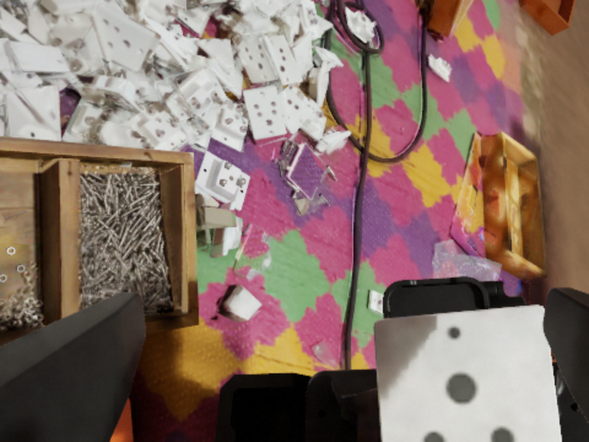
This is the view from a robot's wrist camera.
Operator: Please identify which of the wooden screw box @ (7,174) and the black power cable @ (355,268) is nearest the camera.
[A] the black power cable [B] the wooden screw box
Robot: [B]
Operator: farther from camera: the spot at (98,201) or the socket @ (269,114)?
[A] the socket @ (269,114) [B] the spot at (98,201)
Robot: [A]
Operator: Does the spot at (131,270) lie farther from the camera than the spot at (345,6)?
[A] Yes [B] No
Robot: [B]
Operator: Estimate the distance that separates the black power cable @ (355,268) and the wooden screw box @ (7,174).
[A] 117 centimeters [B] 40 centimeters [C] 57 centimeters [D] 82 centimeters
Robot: [B]
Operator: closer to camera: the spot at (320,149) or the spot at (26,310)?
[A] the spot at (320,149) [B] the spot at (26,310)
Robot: [B]
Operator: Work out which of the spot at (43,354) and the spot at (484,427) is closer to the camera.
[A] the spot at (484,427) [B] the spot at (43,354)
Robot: [B]
